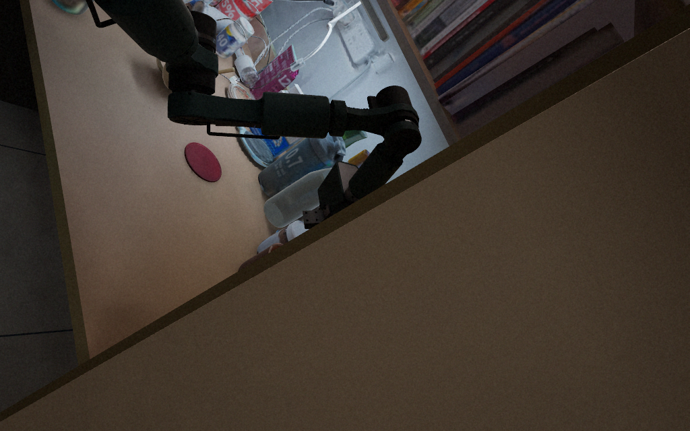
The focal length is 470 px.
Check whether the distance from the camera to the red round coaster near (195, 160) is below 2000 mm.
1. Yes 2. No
1

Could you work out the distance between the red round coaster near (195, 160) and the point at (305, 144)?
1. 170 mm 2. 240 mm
2

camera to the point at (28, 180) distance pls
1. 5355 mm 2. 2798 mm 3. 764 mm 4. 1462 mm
4

